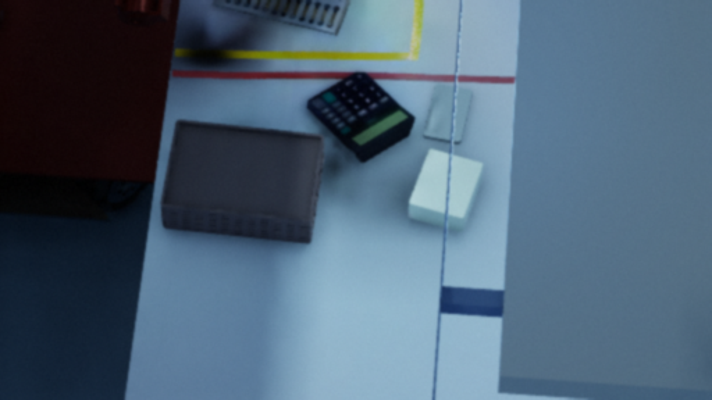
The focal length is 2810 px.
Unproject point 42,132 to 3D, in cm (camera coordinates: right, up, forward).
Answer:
(-56.4, 12.1, 505.0)

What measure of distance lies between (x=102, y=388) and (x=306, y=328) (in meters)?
0.89

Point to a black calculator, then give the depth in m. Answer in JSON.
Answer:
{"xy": [355, 109], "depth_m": 4.468}

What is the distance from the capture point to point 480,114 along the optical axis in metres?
4.49

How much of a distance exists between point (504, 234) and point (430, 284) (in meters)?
0.15

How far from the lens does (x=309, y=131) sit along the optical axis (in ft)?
14.67

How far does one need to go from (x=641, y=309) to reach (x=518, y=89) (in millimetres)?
285

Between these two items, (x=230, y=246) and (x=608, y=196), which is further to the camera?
(x=230, y=246)

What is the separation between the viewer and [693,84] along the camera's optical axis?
9.449ft

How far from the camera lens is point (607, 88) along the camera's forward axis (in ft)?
9.44

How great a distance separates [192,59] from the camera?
14.922ft

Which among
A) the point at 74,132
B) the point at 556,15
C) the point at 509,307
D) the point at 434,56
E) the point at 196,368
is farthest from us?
the point at 74,132

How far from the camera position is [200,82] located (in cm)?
452.3

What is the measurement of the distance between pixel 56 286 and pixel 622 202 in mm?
2517

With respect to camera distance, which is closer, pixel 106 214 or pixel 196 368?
pixel 196 368

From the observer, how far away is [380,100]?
4.47 metres

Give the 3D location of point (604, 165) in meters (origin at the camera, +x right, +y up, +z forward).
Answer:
(0.250, 0.034, 2.824)

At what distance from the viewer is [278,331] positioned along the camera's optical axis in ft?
14.01
